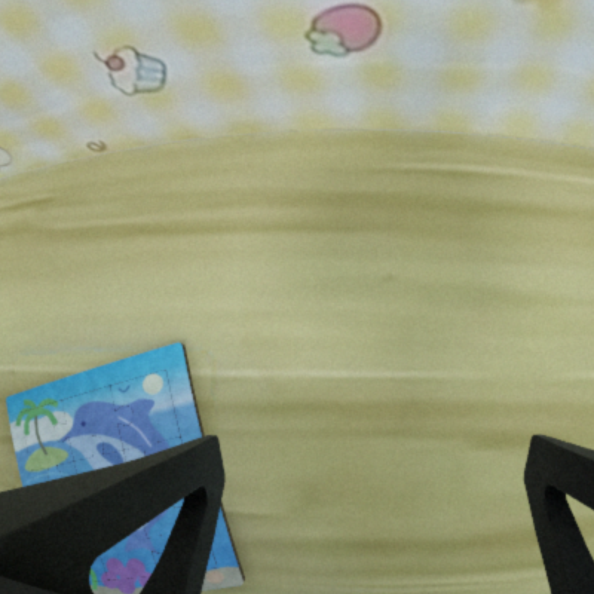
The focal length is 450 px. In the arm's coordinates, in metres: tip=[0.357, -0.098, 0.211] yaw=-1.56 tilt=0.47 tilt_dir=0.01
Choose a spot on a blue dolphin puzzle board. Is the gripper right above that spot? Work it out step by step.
Blue dolphin puzzle board: at (186, 406)
Where the gripper would land: (369, 427)
Gap right in the picture ~ -0.104 m
Gap up in the picture ~ 0.011 m
Picture right, in the arm's axes = (cos(yaw), sin(yaw)) = (cos(-1.56), sin(-1.56)) = (0.011, -1.000)
Picture up, in the arm's axes = (-sin(yaw), cos(yaw)) = (1.000, 0.011)
Move = gap right * picture right + gap up * picture up = -0.104 * (0.011, -1.000) + 0.011 * (1.000, 0.011) = (0.010, 0.104) m
New position = tip + move = (0.357, -0.098) + (0.010, 0.104) = (0.367, 0.006) m
Length of the move = sqrt(0.010**2 + 0.104**2) = 0.104 m
Lined up (within 0.02 m)? 0.104 >= 0.02, so no
